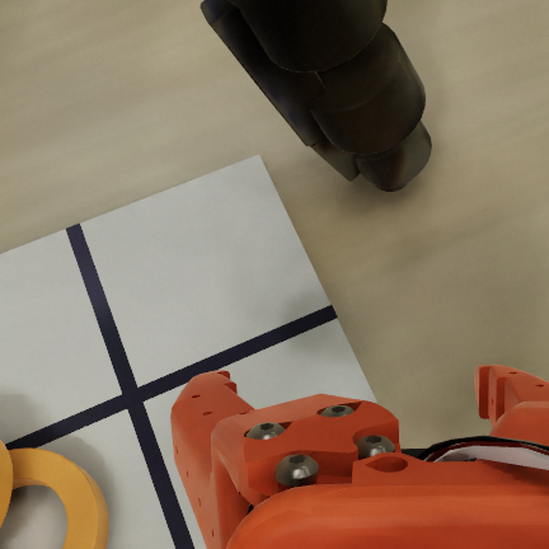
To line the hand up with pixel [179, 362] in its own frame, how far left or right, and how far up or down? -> Move 6.3 cm left and 1.1 cm down.
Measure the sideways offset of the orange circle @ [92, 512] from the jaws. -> Around 7.8 cm left.
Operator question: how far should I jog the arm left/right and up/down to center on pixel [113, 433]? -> Jog 7.8 cm left and 2.7 cm down.
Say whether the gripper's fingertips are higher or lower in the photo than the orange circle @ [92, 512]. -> In the photo, the gripper's fingertips appear higher than the orange circle @ [92, 512].
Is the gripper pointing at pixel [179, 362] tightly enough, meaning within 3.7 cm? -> No
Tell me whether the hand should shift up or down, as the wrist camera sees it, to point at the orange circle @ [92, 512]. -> Down in the wrist-cam view.
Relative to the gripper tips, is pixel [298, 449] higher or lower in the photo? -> Pixel [298, 449] is lower in the photo.
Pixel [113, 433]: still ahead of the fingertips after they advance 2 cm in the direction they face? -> Yes
